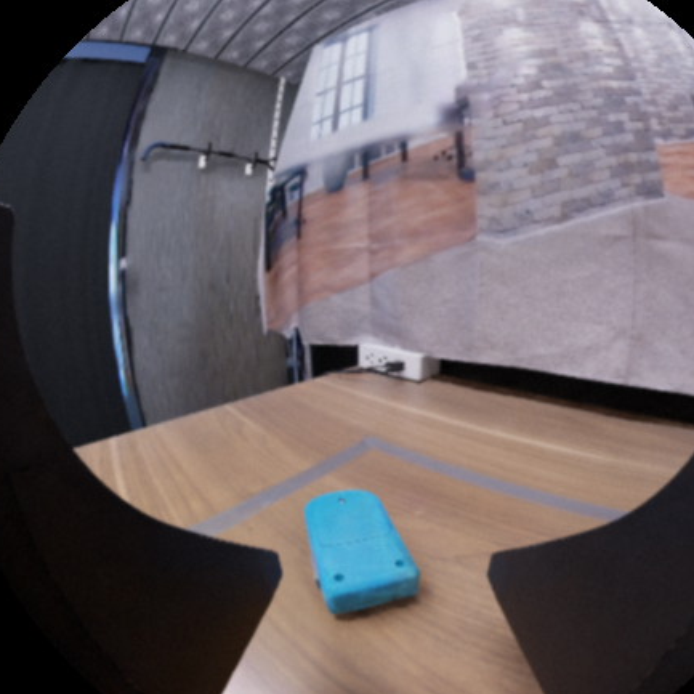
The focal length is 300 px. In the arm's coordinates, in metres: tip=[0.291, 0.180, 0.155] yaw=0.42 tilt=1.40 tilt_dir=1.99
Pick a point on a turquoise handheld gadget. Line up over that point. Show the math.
Turquoise handheld gadget: pixel (380, 564)
Where the gripper would land: (383, 644)
Error right in the image ≈ -0.001 m
Error up in the image ≈ 0.031 m
Image right, in the arm's axes = (cos(yaw), sin(yaw)) = (cos(0.42), sin(0.42)) = (0.913, 0.408)
Image up, in the arm's axes = (-sin(yaw), cos(yaw)) = (-0.408, 0.913)
Move = error right × image right + error up × image up = -0.001 × (0.913, 0.408) + 0.031 × (-0.408, 0.913) = (-0.014, 0.028) m
Goal = tip + move = (0.291, 0.180) + (-0.014, 0.028) = (0.277, 0.208) m
Length of the move = √((-0.014)² + 0.028²) = 0.031 m
Already lined up (within 0.02 m)? 0.031 ≥ 0.02, so no
